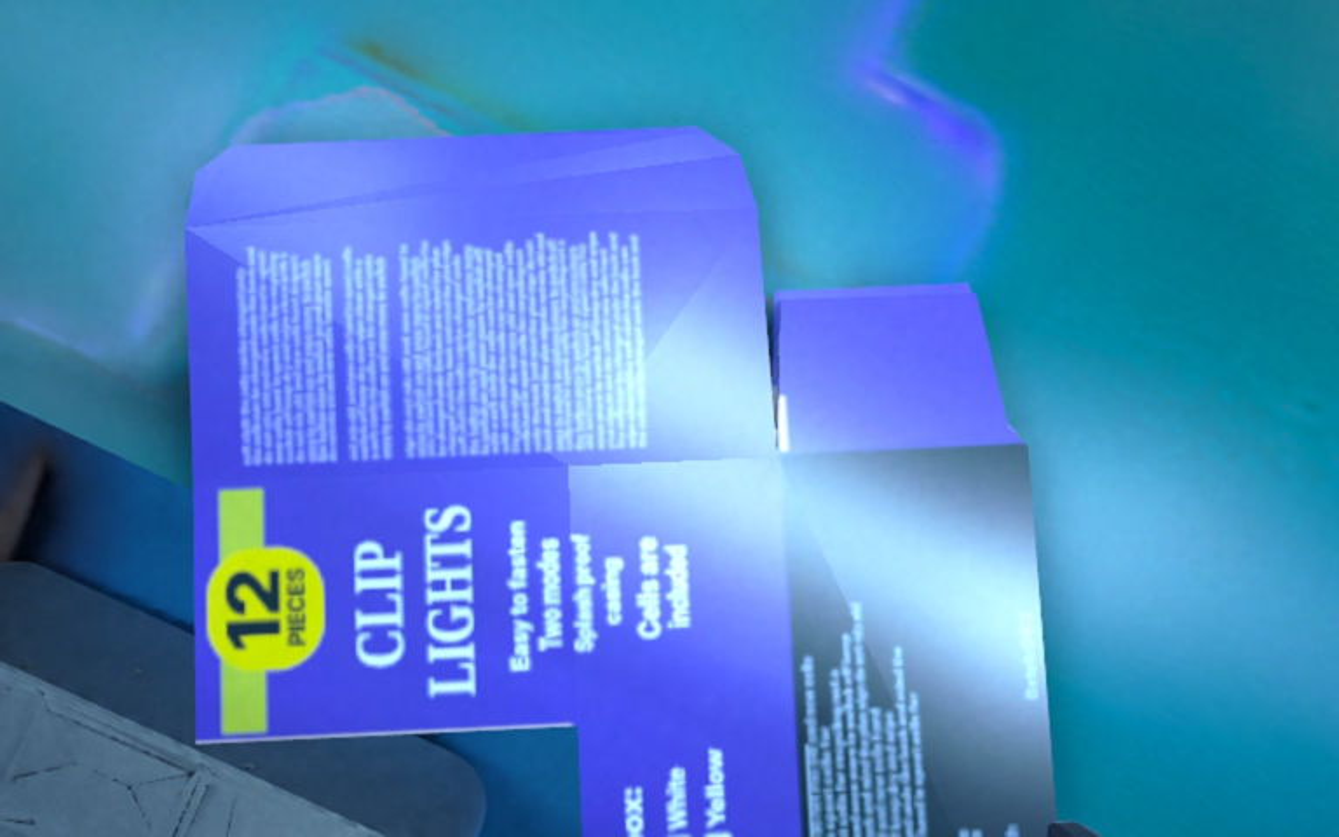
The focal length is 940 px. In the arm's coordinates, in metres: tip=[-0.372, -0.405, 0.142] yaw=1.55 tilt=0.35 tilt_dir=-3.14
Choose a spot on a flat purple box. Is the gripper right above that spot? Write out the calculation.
Flat purple box: pixel (670, 541)
Going straight down, the gripper lands at: (665, 761)
Offset right in the image ≈ 0.002 m
Offset up in the image ≈ 0.035 m
Image right, in the arm's axes = (cos(yaw), sin(yaw)) = (cos(1.55), sin(1.55)) = (0.021, 1.000)
Image up, in the arm's axes = (-sin(yaw), cos(yaw)) = (-1.000, 0.021)
Move = offset right × image right + offset up × image up = 0.002 × (0.021, 1.000) + 0.035 × (-1.000, 0.021) = (-0.035, 0.003) m
Target = tip + move = (-0.372, -0.405) + (-0.035, 0.003) = (-0.407, -0.402) m
Length of the move = √((-0.035)² + 0.003²) = 0.035 m
Lined up (within 0.02 m)? 0.035 ≥ 0.02, so no
